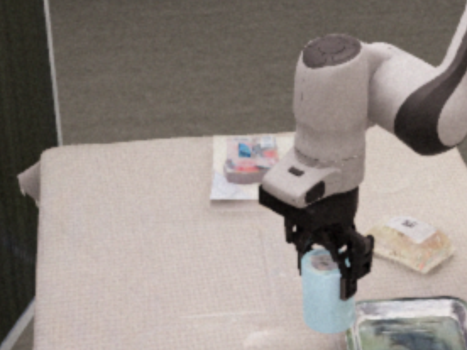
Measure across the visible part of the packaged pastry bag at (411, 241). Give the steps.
True span ≈ 12.5 cm
Endpoints: (372, 226), (448, 256)
Span in pixels = √((448 − 372)² + (256 − 226)²) = 82 px
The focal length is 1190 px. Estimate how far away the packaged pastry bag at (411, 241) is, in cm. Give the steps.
Depth = focal length × true span / span in pixels = 1190 × 12.5 / 82 = 181.4 cm
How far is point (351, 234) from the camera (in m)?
1.471
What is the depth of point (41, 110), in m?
2.692
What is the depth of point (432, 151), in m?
1.397
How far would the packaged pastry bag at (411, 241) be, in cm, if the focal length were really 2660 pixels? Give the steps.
Depth = focal length × true span / span in pixels = 2660 × 12.5 / 82 = 405.5 cm
